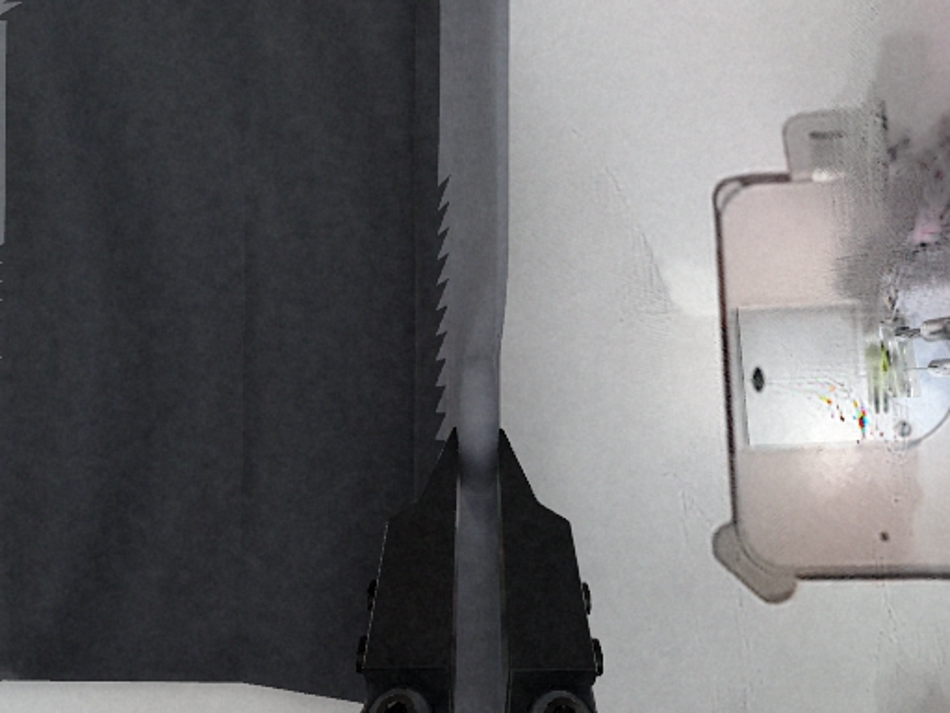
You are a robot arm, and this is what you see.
<question>Could a parallel gripper set to 90 millimeters close around the sewing machine slide plate?</question>
<answer>Yes</answer>
<question>what is distance of the white sewing machine near (895, 342) to the camera
Give it in millimetres. Use a full sentence.</question>
<answer>The depth of the white sewing machine near (895, 342) is 219 millimeters.</answer>
<question>How far is the white sewing machine near (895, 342) from the sewing machine slide plate near (815, 364) in millimetres? Use a full sentence.</question>
<answer>The straight-line distance between the white sewing machine near (895, 342) and the sewing machine slide plate near (815, 364) is 34 millimeters.</answer>
